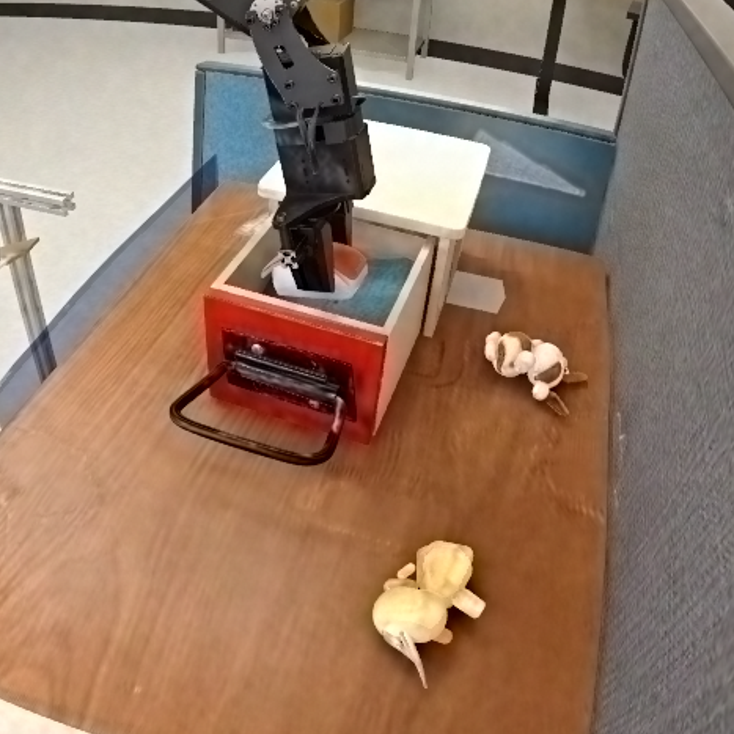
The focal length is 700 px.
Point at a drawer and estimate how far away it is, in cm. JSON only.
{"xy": [267, 332], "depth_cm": 42.0}
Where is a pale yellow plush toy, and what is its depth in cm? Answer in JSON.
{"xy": [437, 587], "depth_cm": 34.3}
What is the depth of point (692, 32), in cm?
41.5
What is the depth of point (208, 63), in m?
0.82
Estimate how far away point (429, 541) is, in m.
0.39
